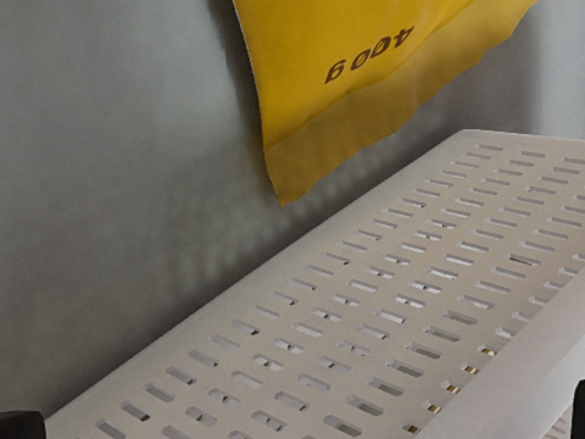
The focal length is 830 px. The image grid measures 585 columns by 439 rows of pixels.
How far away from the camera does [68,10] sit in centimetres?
18.0

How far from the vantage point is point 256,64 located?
8.13 inches

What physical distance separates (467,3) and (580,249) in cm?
8.7

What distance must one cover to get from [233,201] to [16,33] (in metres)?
0.081

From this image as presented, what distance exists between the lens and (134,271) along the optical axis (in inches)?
8.51

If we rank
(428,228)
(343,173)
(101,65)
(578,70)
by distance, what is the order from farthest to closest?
(578,70), (343,173), (428,228), (101,65)

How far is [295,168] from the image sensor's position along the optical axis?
0.775 ft

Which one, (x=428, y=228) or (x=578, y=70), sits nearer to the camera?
(x=428, y=228)

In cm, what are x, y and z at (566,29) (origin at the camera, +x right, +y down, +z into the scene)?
(11.5, -8.0, 34.9)

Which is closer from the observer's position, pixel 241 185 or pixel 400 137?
pixel 241 185

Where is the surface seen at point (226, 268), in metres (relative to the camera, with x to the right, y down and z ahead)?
(-0.019, 0.014, 0.241)

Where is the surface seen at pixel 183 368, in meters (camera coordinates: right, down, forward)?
(-0.027, 0.037, 0.209)

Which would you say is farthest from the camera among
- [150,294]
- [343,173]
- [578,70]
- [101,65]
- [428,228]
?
[578,70]

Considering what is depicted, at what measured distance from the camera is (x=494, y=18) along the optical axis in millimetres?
264

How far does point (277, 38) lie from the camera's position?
0.655ft

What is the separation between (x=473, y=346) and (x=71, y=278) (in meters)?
0.097

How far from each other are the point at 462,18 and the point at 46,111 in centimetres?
13.6

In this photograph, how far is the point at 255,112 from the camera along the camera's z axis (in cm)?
23.1

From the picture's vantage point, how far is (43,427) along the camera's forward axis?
69 millimetres

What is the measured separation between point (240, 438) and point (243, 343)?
0.211 ft

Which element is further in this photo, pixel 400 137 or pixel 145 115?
pixel 400 137

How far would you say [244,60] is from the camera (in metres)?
0.222

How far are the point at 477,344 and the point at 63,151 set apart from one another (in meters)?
0.104
